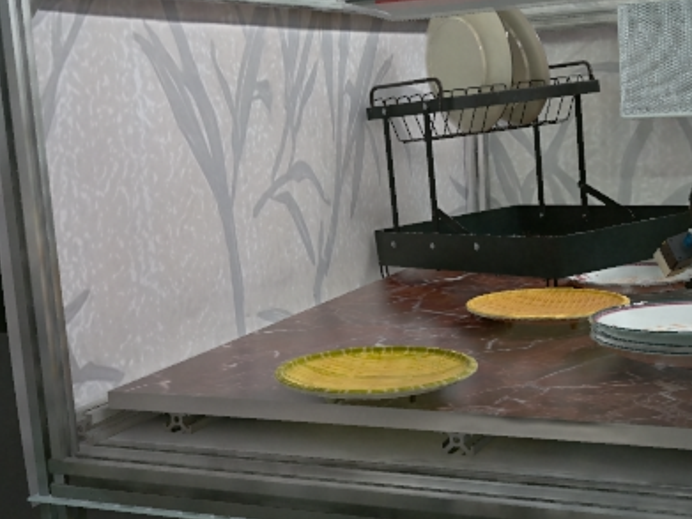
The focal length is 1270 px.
Along the camera's viewing axis, the black dish rack @ (x=505, y=240) is 1.597 metres out.
By my estimate, the white mesh basket @ (x=623, y=112) is 2.056 metres from the camera.
The yellow round plate @ (x=423, y=372) is at a depth of 1.147 metres.
